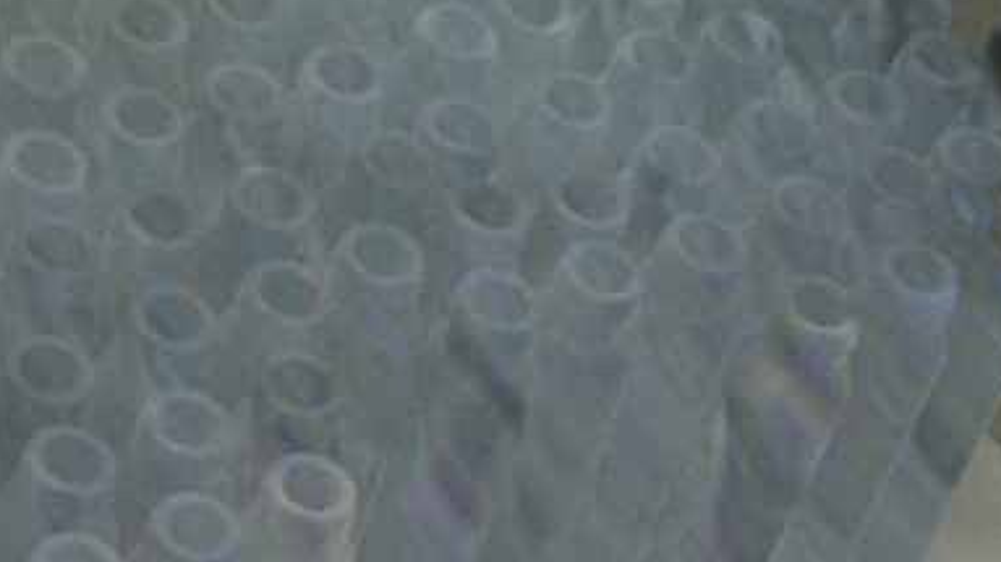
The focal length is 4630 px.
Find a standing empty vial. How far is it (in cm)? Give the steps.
Position in the image: (793, 385)
Edge pixels: (695, 434), (810, 483)
Size in pixels = sqrt((810 - 695)**2 + (483 - 434)**2) = 125 px
Real size ~ 1.7 cm
Distance = focal length * real size / size in pixels = 4630 * 1.7 / 125 = 63.0 cm
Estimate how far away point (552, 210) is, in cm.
59.6
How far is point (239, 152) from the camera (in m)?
0.60
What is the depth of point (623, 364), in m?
0.59
